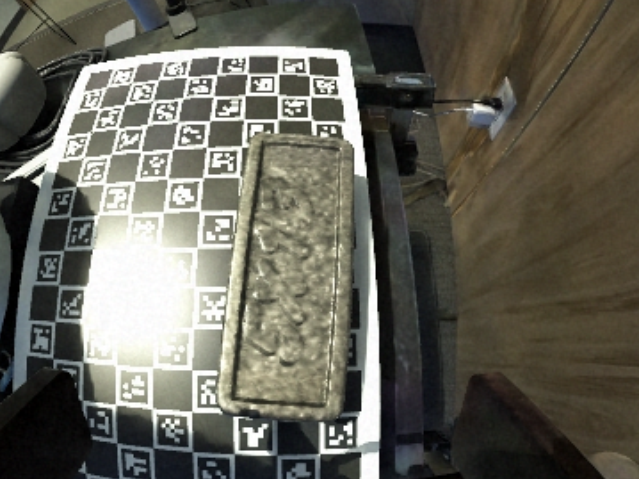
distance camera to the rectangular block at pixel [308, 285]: 13.8 cm
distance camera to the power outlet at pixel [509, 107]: 61.6 cm
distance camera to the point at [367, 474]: 13.8 cm
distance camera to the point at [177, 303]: 15.5 cm
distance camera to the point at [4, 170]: 26.6 cm
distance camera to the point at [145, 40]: 31.7 cm
